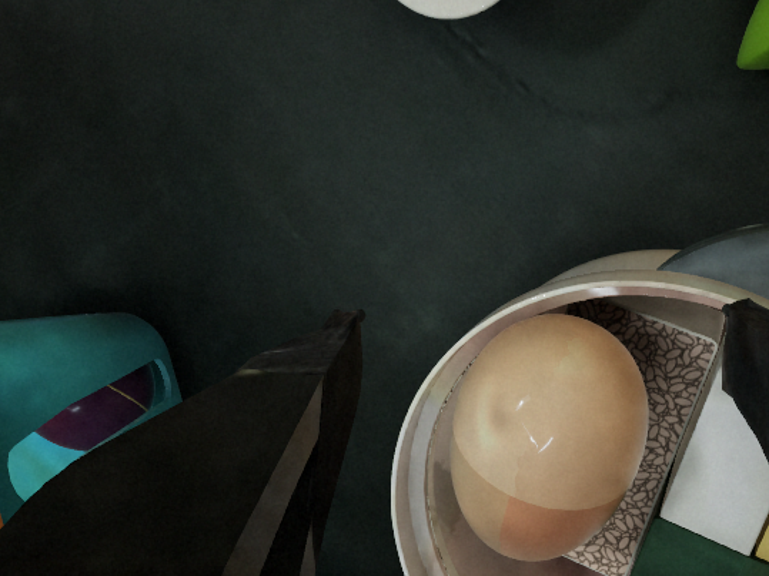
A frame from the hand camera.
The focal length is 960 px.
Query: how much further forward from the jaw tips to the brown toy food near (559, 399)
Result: about 2.8cm
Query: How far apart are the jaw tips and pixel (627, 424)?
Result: about 6.0cm
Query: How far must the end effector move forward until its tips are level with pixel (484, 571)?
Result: about 4.8cm
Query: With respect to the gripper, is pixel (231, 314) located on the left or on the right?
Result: left
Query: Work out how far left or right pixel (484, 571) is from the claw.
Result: left: 0.3cm
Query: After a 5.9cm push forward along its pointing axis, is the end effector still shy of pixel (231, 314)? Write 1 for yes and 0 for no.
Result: 1
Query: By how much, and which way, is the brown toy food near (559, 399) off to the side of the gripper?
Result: right: 0.9cm
